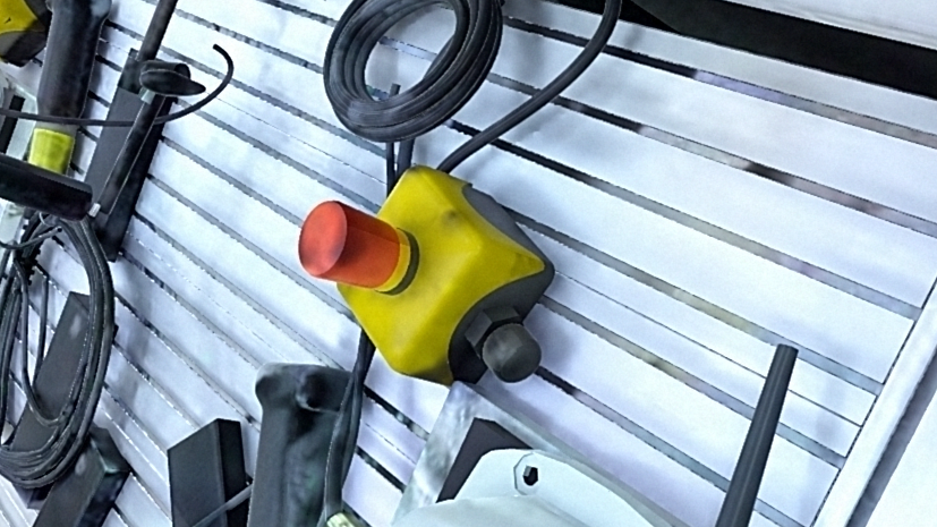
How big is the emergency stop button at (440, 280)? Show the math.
Actual size ≈ 10.8 cm
Opposite edges: (379, 210), (526, 378)
Size in pixels = √((526 - 379)² + (378 - 210)²) = 223 px
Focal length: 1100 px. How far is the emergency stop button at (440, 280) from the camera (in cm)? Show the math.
Distance = focal length × actual size / size in pixels = 1100 × 10.8 / 223 = 53.3 cm
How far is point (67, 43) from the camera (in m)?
0.899
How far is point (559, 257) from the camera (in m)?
0.521
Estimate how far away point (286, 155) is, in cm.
70.1
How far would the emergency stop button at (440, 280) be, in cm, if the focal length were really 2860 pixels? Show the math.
Distance = focal length × actual size / size in pixels = 2860 × 10.8 / 223 = 138.5 cm
